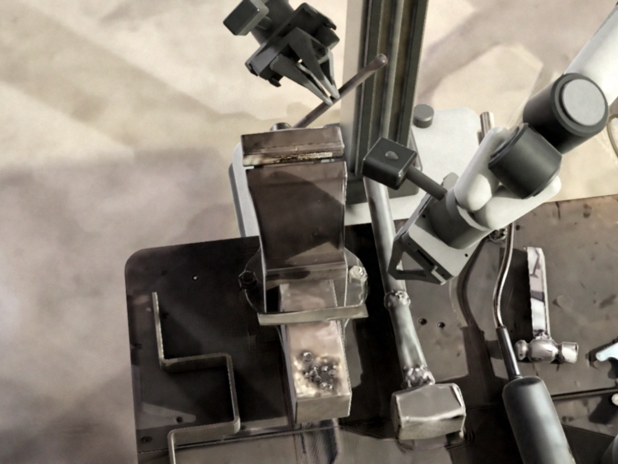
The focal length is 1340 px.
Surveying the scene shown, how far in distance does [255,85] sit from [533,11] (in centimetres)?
63.2

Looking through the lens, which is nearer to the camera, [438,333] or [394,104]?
[438,333]

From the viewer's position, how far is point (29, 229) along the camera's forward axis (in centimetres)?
258.6

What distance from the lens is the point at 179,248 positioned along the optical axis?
1.580 meters

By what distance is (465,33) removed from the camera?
2.857 meters

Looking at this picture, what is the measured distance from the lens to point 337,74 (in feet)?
9.164

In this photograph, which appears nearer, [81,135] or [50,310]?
[50,310]

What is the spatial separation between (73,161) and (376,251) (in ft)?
4.023

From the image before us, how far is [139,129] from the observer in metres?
2.712

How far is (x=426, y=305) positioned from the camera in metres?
1.548

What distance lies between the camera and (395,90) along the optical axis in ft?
7.029

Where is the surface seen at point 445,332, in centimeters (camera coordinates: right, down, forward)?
(15.6, 11.5, 153.0)

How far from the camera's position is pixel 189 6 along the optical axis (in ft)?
9.447

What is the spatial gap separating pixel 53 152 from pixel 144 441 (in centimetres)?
131.7

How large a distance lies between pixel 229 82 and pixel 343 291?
1.361m

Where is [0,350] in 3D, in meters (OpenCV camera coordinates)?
(-0.563, 0.215, 2.454)

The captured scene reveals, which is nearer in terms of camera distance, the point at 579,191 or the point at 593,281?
the point at 593,281
